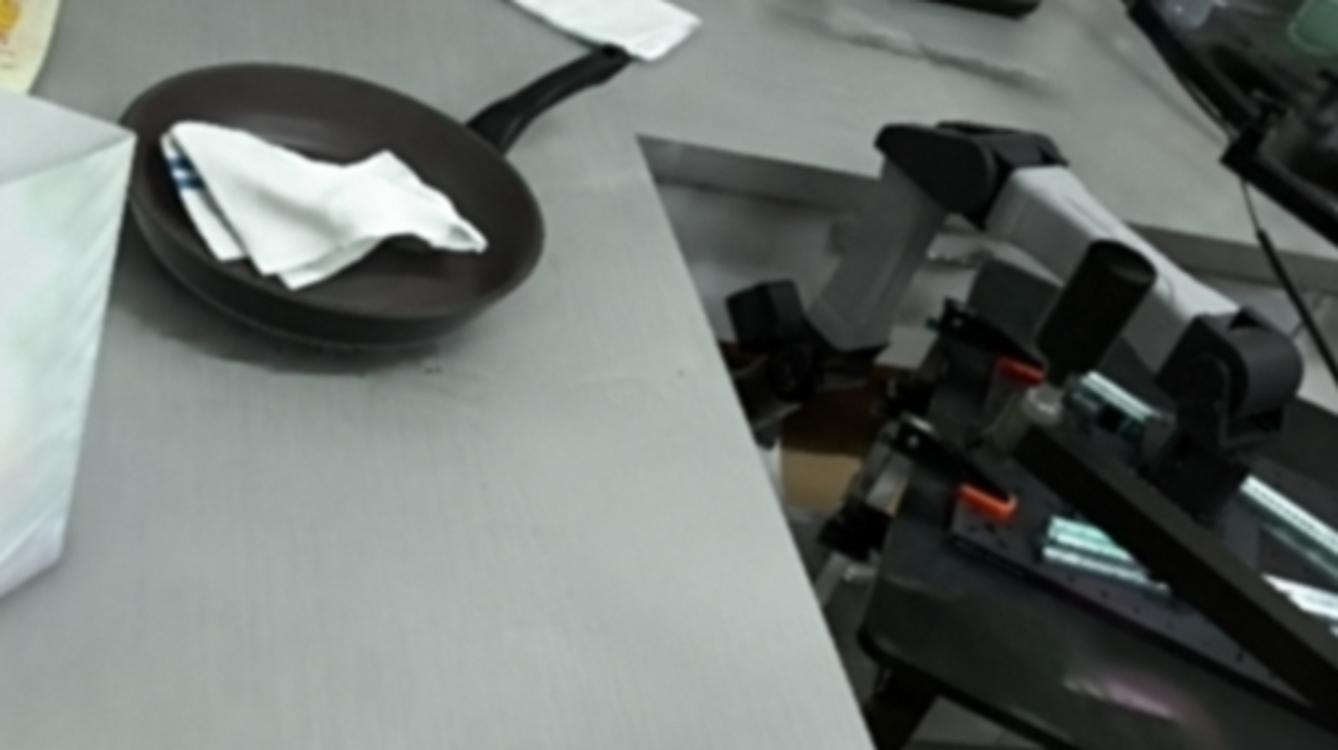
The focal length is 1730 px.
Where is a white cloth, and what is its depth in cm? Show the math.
Pixel: (279, 190)
Opposite edges: (181, 195), (485, 243)
Apparent size = √((485 − 181)² + (243 − 195)²) = 308 px
Real size ≈ 22.1 cm
Depth = focal length × real size / apparent size = 1730 × 22.1 / 308 = 124.1 cm
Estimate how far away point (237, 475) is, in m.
1.061
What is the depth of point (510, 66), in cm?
157.5
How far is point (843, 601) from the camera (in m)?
1.665
